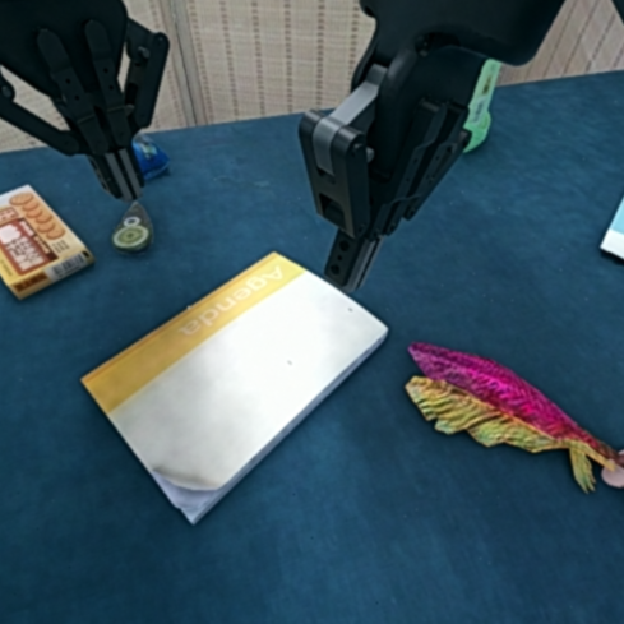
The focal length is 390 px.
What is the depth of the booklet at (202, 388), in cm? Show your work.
Physical size ≈ 20.9 cm
Opposite edges: (135, 453), (318, 277)
Size in pixels = √((318 − 135)² + (453 − 277)²) = 254 px
Distance = focal length × physical size / size in pixels = 390 × 20.9 / 254 = 32.1 cm
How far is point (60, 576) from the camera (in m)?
0.233
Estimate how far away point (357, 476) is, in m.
0.267
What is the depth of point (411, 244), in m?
0.414
